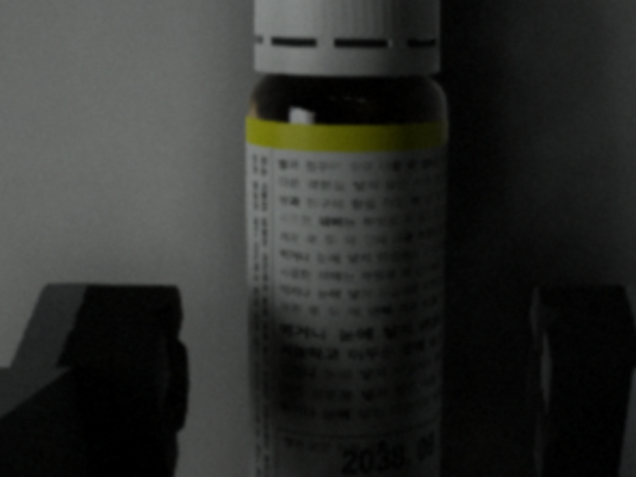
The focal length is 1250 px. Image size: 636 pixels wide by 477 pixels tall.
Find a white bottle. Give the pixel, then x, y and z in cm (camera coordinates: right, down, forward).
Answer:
(320, 443), at (0.0, 2.3, 14.3)

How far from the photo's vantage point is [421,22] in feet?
0.454

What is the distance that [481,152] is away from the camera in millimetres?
160

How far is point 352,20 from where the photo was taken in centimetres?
13.5

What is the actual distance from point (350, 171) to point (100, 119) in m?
0.041

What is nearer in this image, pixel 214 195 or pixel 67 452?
pixel 67 452

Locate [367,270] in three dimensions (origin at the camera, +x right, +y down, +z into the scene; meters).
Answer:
(0.006, 0.004, 0.139)

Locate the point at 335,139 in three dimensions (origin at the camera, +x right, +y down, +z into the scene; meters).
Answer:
(0.002, -0.011, 0.136)

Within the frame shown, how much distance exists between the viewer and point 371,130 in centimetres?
13.6

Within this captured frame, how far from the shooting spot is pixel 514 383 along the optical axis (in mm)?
165

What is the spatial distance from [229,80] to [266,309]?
33 mm

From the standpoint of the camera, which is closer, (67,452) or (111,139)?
(67,452)

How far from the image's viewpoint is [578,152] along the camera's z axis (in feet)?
0.521

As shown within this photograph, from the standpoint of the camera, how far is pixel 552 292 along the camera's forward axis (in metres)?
0.135

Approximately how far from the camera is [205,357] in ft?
0.549

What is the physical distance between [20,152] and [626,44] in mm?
79

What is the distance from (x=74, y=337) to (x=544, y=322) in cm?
5.0
